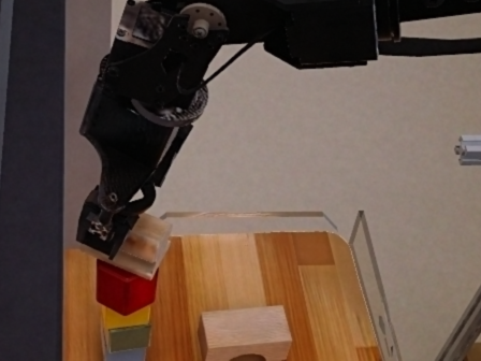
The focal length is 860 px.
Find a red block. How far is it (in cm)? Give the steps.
Location: (122, 284)
Edges: (95, 285), (156, 293)
Span in the image = √((156 − 95)² + (293 − 285)²) = 62 px
Actual span ≈ 3.9 cm
Distance = focal length × actual span / span in the image = 860 × 3.9 / 62 = 54.1 cm
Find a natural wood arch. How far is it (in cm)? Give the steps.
Location: (268, 321)
Edges: (198, 339), (289, 332)
Span in the image = √((289 − 198)² + (339 − 332)²) = 91 px
Actual span ≈ 6.6 cm
Distance = focal length × actual span / span in the image = 860 × 6.6 / 91 = 62.4 cm
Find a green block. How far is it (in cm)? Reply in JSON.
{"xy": [115, 345], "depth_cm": 58.4}
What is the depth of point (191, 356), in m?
0.626
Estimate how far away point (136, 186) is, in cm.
44.3
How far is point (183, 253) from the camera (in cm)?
68.8
